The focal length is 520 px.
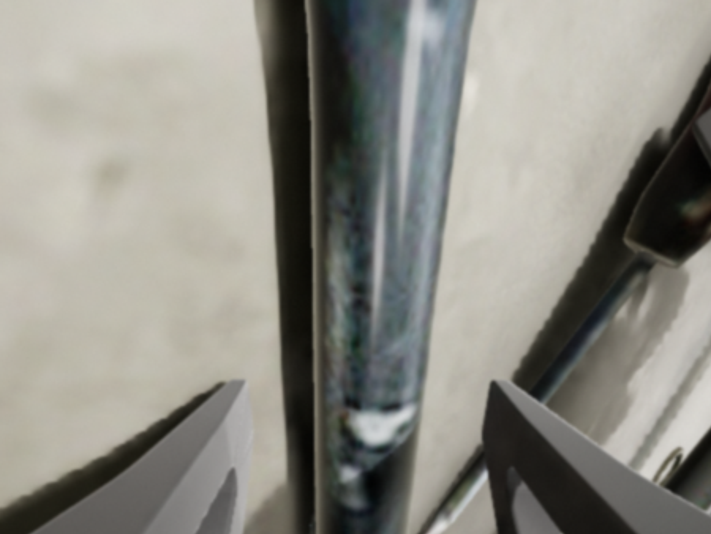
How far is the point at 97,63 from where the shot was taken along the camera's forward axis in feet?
0.215

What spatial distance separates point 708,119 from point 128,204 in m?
0.148

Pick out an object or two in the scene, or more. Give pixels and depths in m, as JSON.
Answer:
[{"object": "long black tube", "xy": [362, 117], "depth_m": 0.067}]

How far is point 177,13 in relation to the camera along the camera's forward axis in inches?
2.71

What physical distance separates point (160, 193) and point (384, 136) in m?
0.034

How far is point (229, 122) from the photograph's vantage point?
0.079m

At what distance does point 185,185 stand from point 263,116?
1.6 cm

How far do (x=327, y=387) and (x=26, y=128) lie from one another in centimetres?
5.8

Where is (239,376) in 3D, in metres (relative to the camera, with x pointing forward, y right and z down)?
(0.100, -0.022, 0.021)

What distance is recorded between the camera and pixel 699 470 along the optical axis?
268 millimetres

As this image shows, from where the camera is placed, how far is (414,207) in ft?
0.238

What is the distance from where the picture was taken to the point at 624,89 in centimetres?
14.1

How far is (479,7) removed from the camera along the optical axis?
0.326 feet

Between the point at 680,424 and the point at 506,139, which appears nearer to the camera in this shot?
the point at 506,139

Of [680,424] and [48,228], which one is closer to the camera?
[48,228]

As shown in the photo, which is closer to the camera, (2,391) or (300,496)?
(2,391)

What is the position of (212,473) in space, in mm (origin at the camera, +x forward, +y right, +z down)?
(69, -19, 28)

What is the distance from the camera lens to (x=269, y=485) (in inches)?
4.63
